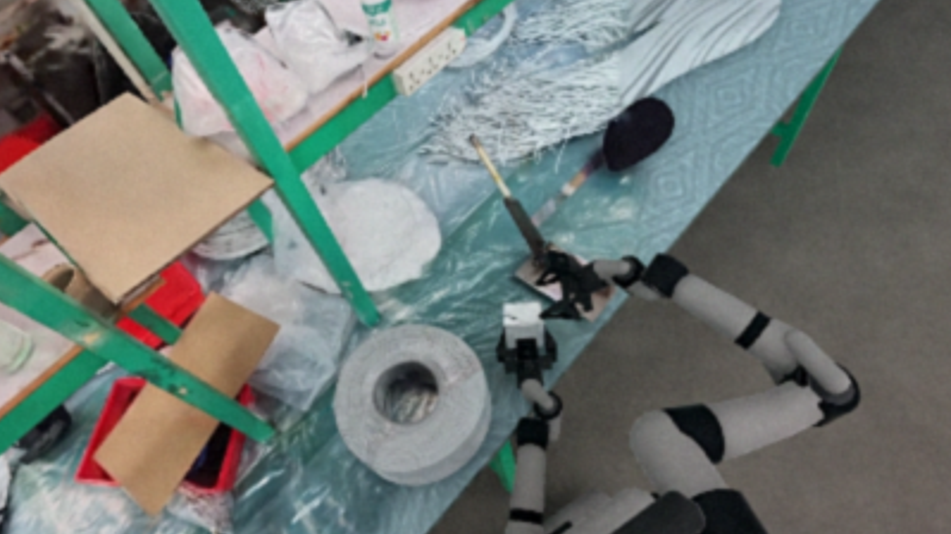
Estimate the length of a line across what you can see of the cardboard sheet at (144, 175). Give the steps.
Real size ≈ 27.1 cm
Edges: (54, 243), (197, 136)
Size in pixels = √((197 - 54)² + (243 - 136)²) = 179 px
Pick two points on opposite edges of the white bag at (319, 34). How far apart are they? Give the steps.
Real size ≈ 15.4 cm
Edges: (295, 0), (345, 70)
Size in pixels = √((345 - 295)² + (70 - 0)²) = 86 px
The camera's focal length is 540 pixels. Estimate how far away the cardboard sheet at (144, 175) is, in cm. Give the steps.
Depth = focal length · real size / size in pixels = 540 · 27.1 / 179 = 81.8 cm
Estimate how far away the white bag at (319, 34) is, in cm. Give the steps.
Depth = focal length · real size / size in pixels = 540 · 15.4 / 86 = 96.7 cm
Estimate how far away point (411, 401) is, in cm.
120.6
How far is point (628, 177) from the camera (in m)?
1.42
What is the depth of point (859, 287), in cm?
193.2
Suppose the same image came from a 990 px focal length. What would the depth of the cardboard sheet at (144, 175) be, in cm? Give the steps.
Depth = focal length · real size / size in pixels = 990 · 27.1 / 179 = 149.9 cm
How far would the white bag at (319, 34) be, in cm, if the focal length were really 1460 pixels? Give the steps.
Depth = focal length · real size / size in pixels = 1460 · 15.4 / 86 = 261.4 cm
